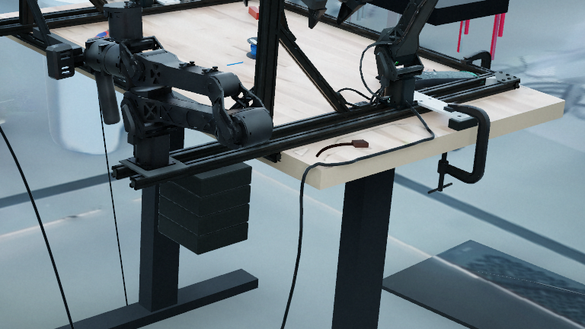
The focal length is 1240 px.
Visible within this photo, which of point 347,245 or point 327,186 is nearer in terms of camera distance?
point 327,186

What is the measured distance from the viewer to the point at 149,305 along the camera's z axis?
343.5 cm

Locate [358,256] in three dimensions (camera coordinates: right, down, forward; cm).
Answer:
(14.5, 20.3, 273.9)

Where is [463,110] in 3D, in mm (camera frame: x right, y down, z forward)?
(350, -110, 2543)

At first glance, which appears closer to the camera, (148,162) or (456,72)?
(148,162)

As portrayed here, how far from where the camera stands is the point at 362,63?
292.2 cm

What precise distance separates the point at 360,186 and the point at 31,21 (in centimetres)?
90.1

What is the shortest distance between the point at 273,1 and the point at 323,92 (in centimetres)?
25.9

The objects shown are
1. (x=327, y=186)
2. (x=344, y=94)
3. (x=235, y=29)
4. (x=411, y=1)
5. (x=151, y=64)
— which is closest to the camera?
(x=151, y=64)

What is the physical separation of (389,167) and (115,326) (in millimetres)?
1224

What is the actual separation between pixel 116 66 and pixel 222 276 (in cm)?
158.1

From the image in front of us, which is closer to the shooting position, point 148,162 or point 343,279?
point 148,162

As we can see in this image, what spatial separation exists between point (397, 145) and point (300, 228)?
0.268 meters

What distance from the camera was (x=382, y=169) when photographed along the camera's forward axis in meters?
2.404

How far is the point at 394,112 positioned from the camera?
8.375ft

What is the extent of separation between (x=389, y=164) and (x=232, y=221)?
342 mm

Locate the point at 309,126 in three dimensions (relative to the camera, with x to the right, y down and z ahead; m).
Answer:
(0.034, -0.075, 2.474)

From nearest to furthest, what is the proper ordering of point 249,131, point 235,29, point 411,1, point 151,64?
point 249,131
point 151,64
point 411,1
point 235,29

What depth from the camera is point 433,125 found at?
255.6cm

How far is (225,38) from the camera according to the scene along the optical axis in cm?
303.4

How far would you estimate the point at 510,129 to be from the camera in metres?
2.663

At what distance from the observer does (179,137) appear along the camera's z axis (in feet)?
10.809

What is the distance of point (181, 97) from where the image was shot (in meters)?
2.541
